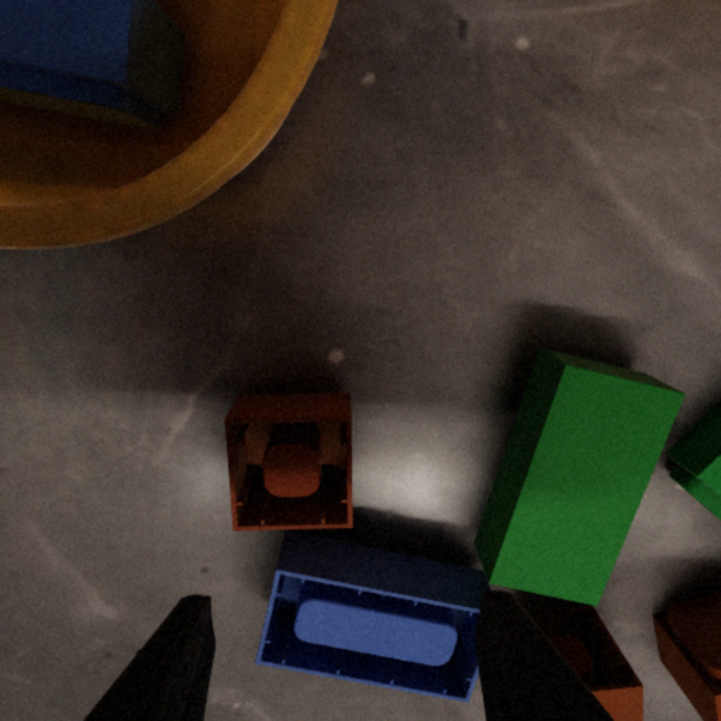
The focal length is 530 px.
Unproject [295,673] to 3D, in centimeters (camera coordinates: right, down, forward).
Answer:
(-2.2, 10.7, 18.0)

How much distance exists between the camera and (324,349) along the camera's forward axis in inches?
6.02

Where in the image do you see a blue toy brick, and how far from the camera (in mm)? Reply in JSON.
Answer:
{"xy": [423, 616], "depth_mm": 152}

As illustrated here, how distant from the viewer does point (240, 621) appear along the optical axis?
17.5 cm

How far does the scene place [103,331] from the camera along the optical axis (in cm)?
15.1

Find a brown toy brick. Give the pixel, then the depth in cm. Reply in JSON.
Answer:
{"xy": [303, 482], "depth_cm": 13.9}

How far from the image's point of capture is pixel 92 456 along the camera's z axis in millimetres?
160

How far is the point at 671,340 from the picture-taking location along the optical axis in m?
0.153

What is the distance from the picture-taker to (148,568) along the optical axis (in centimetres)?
17.0

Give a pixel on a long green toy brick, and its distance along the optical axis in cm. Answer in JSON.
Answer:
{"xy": [575, 502], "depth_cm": 13.9}

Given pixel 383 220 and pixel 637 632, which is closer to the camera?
pixel 383 220

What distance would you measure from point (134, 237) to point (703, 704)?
0.211 m

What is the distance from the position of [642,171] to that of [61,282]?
162 mm

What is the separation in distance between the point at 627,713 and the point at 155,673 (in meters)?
0.137

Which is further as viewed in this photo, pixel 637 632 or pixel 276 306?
pixel 637 632

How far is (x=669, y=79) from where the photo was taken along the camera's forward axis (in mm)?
136

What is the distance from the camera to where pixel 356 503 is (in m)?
0.165

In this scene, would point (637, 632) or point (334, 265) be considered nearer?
point (334, 265)

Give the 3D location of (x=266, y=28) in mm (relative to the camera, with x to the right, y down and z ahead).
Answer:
(-23, -82, 130)

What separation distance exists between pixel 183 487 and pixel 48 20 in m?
0.122
